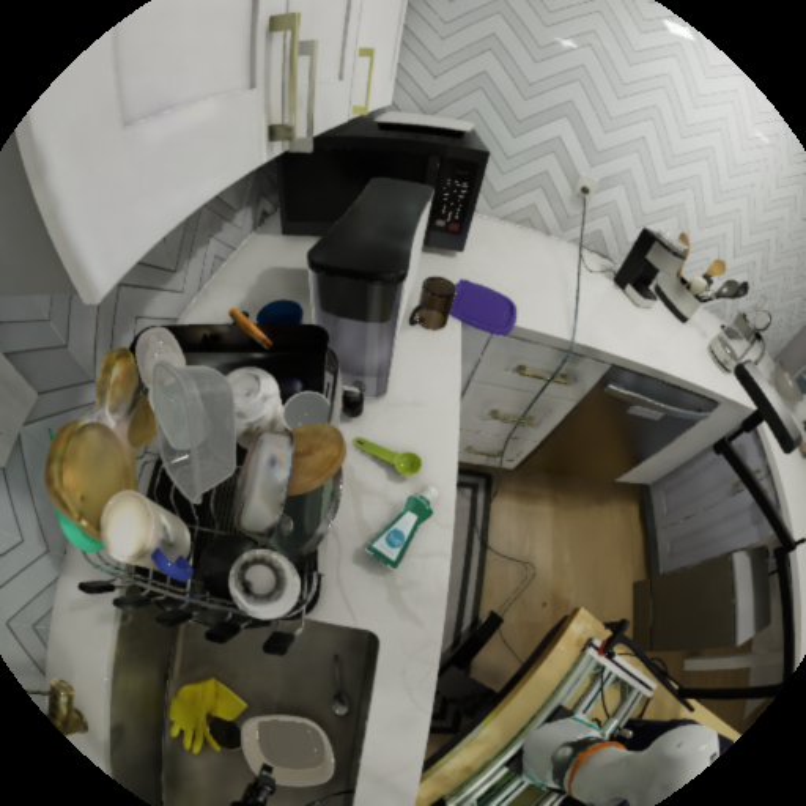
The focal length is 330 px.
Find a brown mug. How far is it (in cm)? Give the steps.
Location: (433, 317)
Edges: (425, 329), (441, 277)
Span in the image = √((441 − 425)² + (329 − 277)²) = 54 px
Actual span ≈ 11.4 cm
Distance from the camera = focal length × actual span / span in the image = 330 × 11.4 / 54 = 69.7 cm
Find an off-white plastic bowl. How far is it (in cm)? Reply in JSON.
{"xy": [312, 761], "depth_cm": 33.6}
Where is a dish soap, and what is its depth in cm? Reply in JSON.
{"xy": [408, 520], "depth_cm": 42.4}
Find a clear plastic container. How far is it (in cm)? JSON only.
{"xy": [183, 447], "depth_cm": 35.7}
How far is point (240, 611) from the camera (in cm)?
24.7
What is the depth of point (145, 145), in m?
0.112
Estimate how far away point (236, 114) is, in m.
0.181
